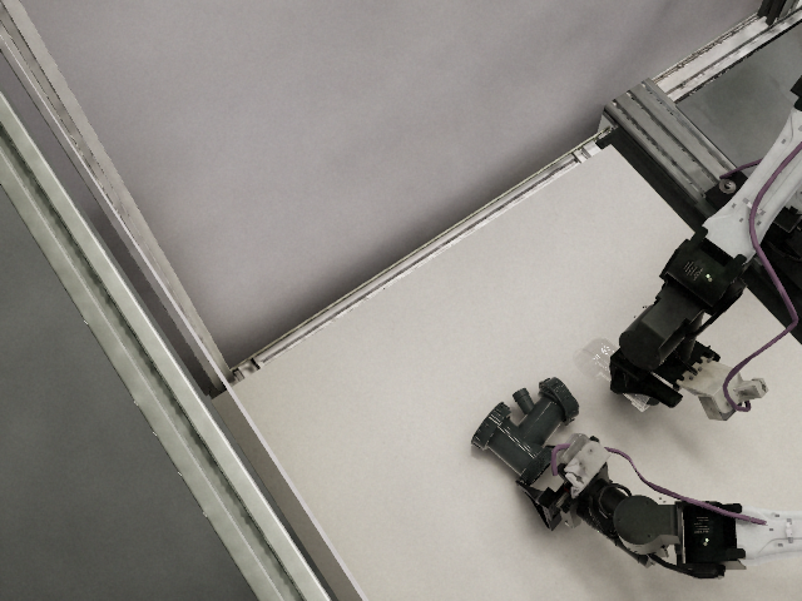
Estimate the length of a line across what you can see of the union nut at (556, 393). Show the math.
Actual size ≈ 6.6 cm
Opposite edges: (547, 378), (573, 419)
Size in the image = √((573 - 547)² + (419 - 378)²) = 49 px
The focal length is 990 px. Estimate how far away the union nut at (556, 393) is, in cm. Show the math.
Distance from the camera = focal length · actual size / size in the image = 990 · 6.6 / 49 = 133.3 cm
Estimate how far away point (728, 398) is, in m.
1.191
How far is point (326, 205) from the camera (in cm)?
127.7
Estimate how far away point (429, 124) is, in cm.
127.2
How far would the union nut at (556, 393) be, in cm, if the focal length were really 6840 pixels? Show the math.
Distance from the camera = focal length · actual size / size in the image = 6840 · 6.6 / 49 = 921.3 cm
